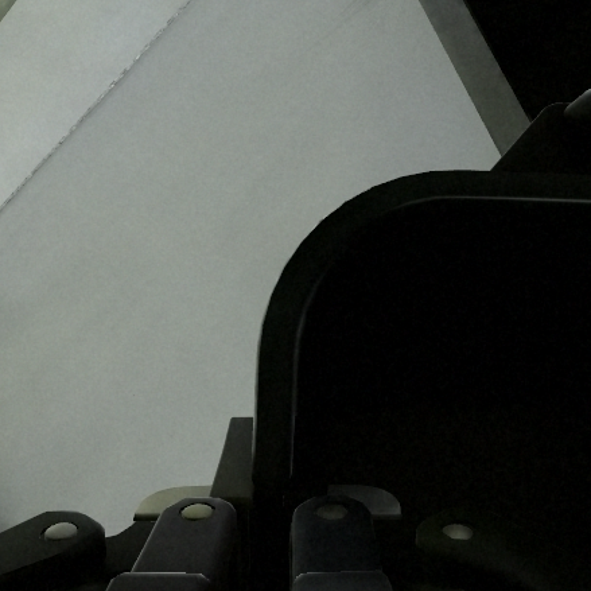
Identify whichever of point <496, 391> and point <403, 193> lies farther from the camera.
=> point <496, 391>
I'd like the distance from the camera to point <539, 461>. (in centimetres) Leave out the unit.
=> 30.0
Is point <505, 179> less than 20 cm out from the lens?
=> yes
What distance separates point <197, 430> from point <403, 193>? (in centimetres) Leave out the unit.
=> 40.0
What is the distance between the camera and point <304, 31>? (in centimetres) Leave out the unit.
=> 48.9
